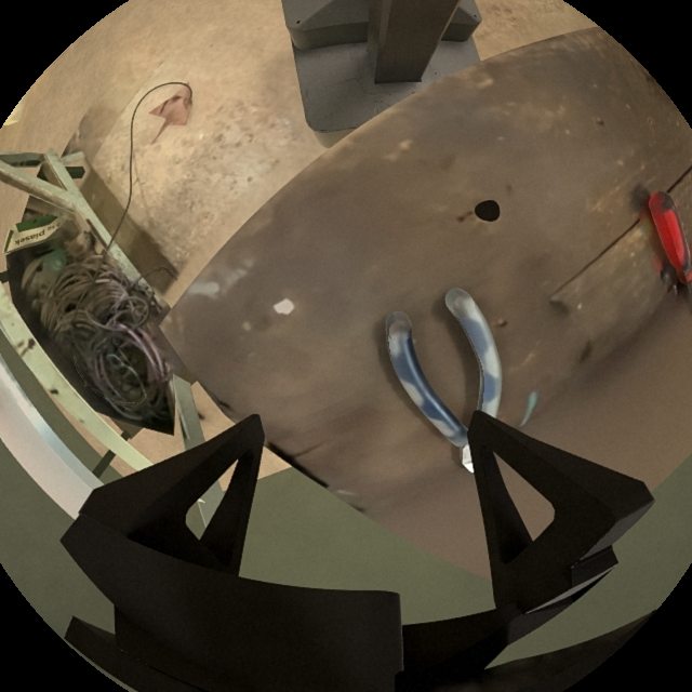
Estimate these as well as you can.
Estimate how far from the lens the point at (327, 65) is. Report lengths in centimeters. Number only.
46.1
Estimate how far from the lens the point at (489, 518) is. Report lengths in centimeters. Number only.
8.1
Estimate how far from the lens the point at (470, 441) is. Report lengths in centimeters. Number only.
10.6
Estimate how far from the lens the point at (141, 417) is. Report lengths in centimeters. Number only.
76.6
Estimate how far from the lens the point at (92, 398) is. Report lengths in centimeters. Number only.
73.2
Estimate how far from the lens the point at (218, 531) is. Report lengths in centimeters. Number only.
8.0
